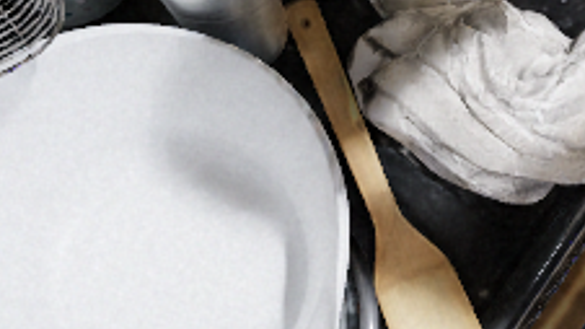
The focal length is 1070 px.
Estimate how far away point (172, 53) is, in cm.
70.1
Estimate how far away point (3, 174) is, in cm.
72.7
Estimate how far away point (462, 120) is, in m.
0.72
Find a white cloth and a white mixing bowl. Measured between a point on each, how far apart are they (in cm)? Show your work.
White cloth: pixel (446, 104), depth ≈ 72.4 cm
White mixing bowl: pixel (169, 213), depth ≈ 78.1 cm
Difference across the image ≈ 21.3 cm
Depth difference = 78.1 - 72.4 = 5.7 cm
Straight-line distance = sqrt(difference across the image^2 + depth difference^2) = sqrt(21.3^2 + 5.7^2) = 22.0 cm
